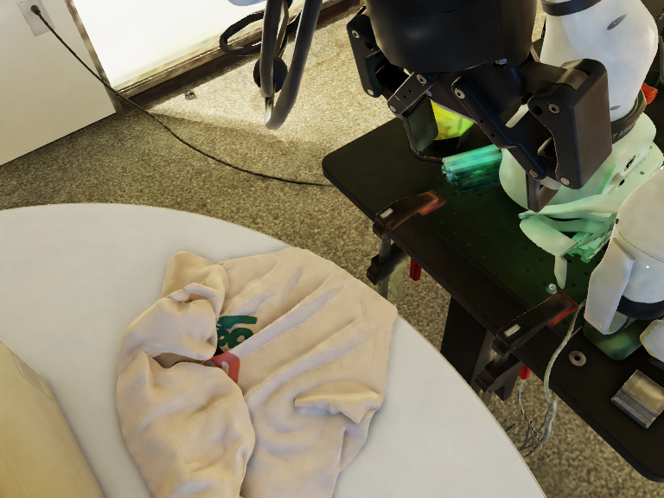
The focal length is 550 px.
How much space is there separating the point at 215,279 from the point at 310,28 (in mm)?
608

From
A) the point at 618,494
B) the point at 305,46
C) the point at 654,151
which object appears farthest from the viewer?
the point at 618,494

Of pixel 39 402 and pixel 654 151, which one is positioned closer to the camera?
pixel 39 402

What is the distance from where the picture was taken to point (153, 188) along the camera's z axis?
75.61 inches

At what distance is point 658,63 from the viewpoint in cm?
88.3

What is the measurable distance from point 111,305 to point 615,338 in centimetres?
63.5

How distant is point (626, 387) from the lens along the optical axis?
1.979 feet

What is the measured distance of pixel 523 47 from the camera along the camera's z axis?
0.244m

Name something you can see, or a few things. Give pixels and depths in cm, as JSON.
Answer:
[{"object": "white rounded casing", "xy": [634, 240], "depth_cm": 49.3}, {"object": "pink cloth", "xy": [296, 348], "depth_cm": 69.3}, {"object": "small metal block", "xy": [644, 401], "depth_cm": 59.3}]

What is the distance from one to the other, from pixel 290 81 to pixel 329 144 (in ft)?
6.081

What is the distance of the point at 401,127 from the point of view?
0.910 meters

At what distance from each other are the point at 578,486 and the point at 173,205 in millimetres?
1424

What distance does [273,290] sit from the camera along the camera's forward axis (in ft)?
2.420

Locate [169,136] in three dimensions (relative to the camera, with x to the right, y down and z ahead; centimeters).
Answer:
(-61.3, -42.4, 208.4)

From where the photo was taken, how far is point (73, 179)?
197.6 centimetres

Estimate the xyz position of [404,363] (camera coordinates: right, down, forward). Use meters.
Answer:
(0.088, 0.139, 0.674)

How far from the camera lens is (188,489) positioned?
0.570 m

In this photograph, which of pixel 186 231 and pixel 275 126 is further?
pixel 186 231
